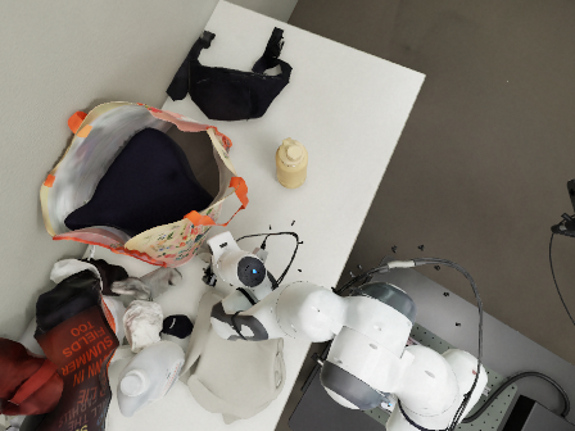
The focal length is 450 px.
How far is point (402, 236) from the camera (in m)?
2.284
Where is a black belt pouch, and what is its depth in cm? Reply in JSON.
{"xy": [214, 86], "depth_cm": 143.5}
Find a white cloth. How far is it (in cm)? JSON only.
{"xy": [58, 268], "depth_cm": 126.5}
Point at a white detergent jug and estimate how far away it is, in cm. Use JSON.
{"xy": [164, 359], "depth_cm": 115.6}
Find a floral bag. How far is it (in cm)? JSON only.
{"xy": [164, 241], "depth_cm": 118.0}
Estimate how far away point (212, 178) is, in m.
1.445
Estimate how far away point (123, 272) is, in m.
1.378
